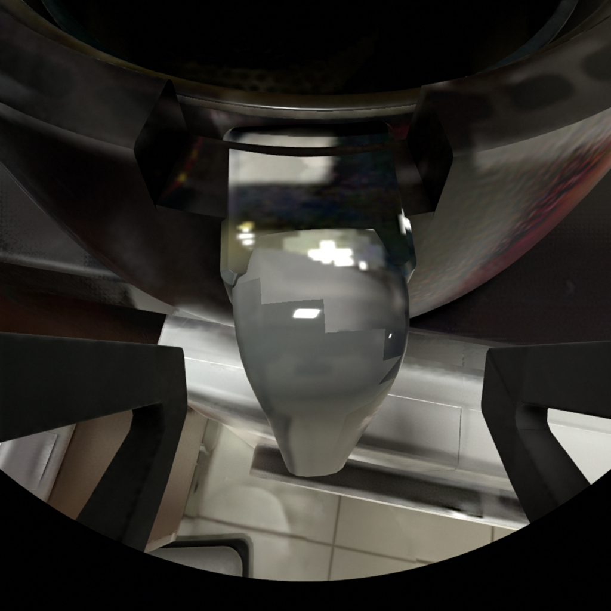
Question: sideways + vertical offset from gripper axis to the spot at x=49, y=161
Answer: 6.6 centimeters to the left, 4.5 centimeters up

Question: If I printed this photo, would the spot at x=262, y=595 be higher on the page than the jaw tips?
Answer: no

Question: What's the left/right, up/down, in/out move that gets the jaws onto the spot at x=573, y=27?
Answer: 9.2 centimeters to the right, 9.6 centimeters up, 9.6 centimeters forward

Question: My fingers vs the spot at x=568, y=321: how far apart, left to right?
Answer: 11.9 centimeters to the right

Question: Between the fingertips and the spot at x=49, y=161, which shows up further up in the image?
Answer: the spot at x=49, y=161

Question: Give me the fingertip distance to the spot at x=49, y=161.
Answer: approx. 8.2 centimeters

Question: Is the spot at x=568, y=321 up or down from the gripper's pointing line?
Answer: down

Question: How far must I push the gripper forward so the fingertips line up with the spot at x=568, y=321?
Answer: approx. 11.6 centimeters

